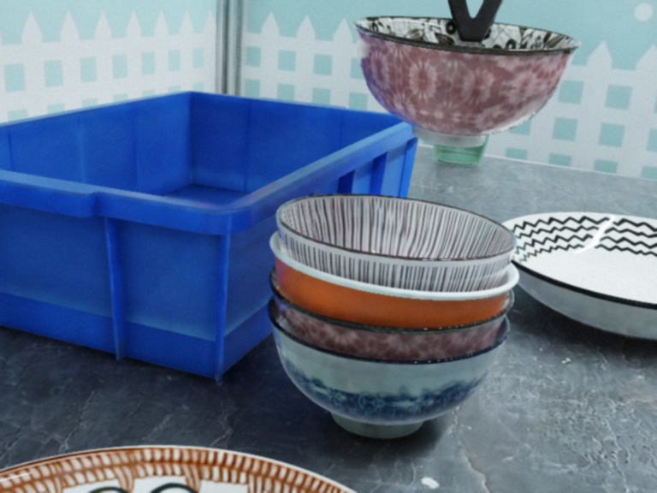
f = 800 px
Can you tell how much farther the camera is from pixel [625, 359] than from the patterned bowl at [519, 65], in millimeters? -> 118 mm
The patterned bowl at [519, 65] from pixel [292, 125], distance, in millimeters? -> 388 mm
Find the distance between pixel [136, 253] and the camera. In millimeters, please. -> 428 mm
Hey, which is nearer the camera, pixel [464, 243] or pixel [292, 125]? -> pixel [464, 243]
Pixel [640, 34] and pixel [42, 226]: which of them is farther from the lens? -> pixel [640, 34]
Find the depth of pixel [327, 368]. In millimeters, please. -> 349 mm
